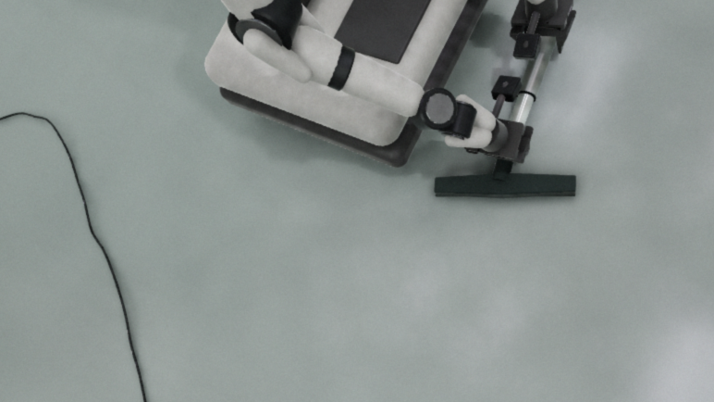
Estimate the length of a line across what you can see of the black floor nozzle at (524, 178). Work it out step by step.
Actual size ≈ 27.3 cm
Endpoints: (434, 178), (575, 178)
Apparent size = 575 - 434 = 141 px
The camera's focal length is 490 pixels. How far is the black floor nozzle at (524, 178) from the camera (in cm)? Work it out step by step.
Depth = focal length * actual size / apparent size = 490 * 27.3 / 141 = 94.9 cm
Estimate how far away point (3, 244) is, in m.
1.353
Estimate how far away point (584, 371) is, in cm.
88.5
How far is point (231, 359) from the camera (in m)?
1.085
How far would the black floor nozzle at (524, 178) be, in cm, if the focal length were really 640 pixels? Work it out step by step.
Depth = focal length * actual size / apparent size = 640 * 27.3 / 141 = 123.9 cm
